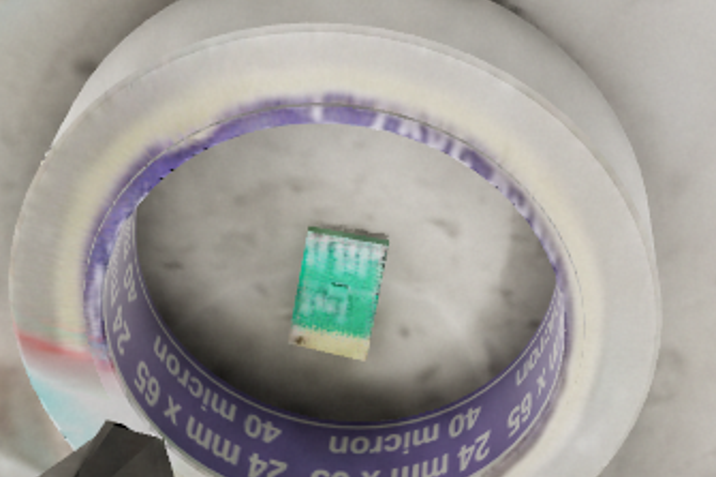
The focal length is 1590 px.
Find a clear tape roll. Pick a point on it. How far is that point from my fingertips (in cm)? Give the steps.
Where the fingertips would meet: pixel (499, 427), depth ≈ 14.1 cm
Clear tape roll: pixel (272, 65), depth ≈ 22.6 cm
Ahead = object depth − fingertip depth = 22.6 − 14.1 = 8.5 cm
Right of the fingertips ≈ -2.8 cm
Down from the fingertips ≈ -4.5 cm
Straight-line distance = √(ahead² + right² + down²) = √(8.5² + (-2.8)² + (-4.5)²) = 10.0 cm
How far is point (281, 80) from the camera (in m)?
0.227
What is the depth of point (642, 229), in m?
0.238
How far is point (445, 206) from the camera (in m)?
0.267
